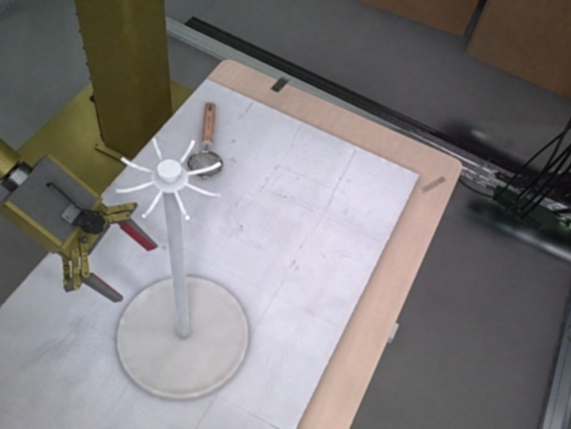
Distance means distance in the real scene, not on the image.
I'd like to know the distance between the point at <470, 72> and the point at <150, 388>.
~1.94 meters
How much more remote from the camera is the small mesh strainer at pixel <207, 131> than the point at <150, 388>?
~0.30 meters
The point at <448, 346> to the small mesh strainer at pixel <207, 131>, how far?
~0.96 meters
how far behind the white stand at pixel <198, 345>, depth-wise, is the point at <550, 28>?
~1.24 meters
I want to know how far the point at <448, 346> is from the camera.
~1.72 meters
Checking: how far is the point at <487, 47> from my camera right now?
~2.41 meters
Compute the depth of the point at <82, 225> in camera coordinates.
~0.80 meters
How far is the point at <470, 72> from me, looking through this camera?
~2.42 meters
